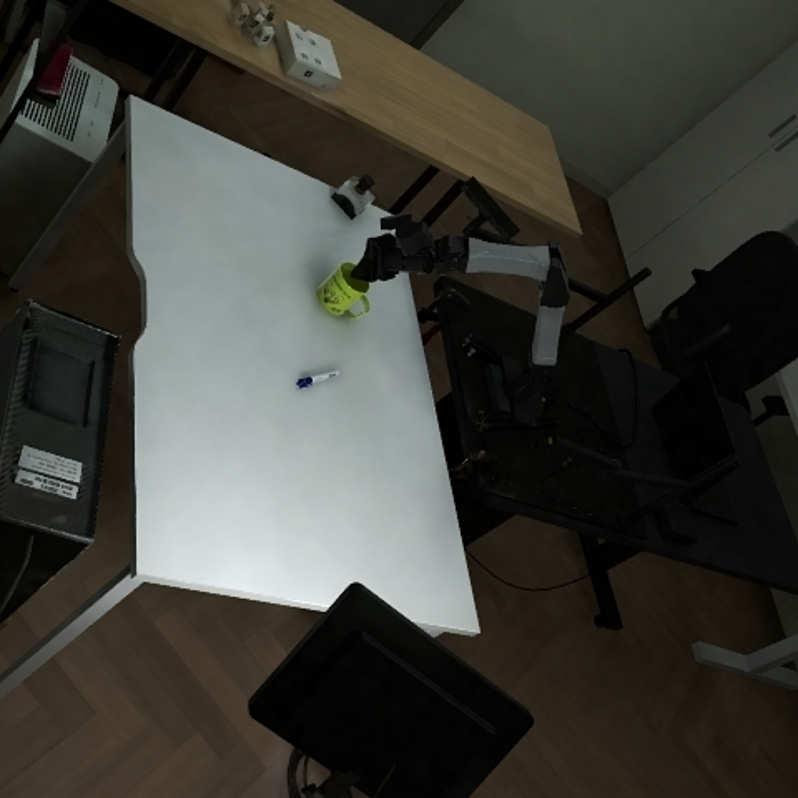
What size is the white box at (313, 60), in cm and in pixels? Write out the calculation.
True span ≈ 20.4 cm
Endpoints: (277, 39), (340, 75)
Apparent span = √((340 - 277)² + (75 - 39)²) = 73 px
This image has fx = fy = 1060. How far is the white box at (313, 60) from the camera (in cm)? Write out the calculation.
Distance = focal length · true span / apparent span = 1060 · 20.4 / 73 = 296.2 cm
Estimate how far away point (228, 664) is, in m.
2.668
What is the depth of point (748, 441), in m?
3.466
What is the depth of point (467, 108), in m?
3.612
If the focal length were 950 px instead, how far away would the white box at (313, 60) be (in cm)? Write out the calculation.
Distance = focal length · true span / apparent span = 950 · 20.4 / 73 = 265.5 cm
